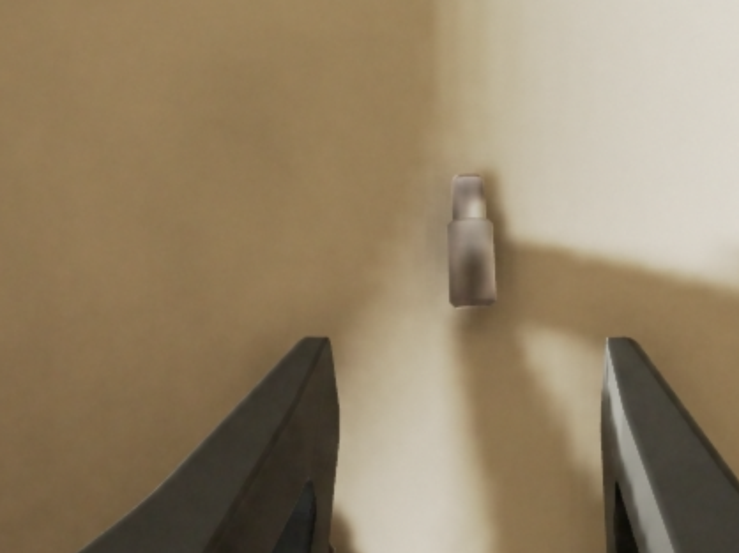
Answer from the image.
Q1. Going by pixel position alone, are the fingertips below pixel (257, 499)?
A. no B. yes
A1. A

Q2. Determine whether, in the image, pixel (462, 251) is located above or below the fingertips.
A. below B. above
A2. B

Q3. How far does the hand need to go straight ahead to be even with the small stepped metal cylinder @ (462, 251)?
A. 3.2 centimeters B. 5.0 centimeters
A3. A

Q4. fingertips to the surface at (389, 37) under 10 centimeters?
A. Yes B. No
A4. A

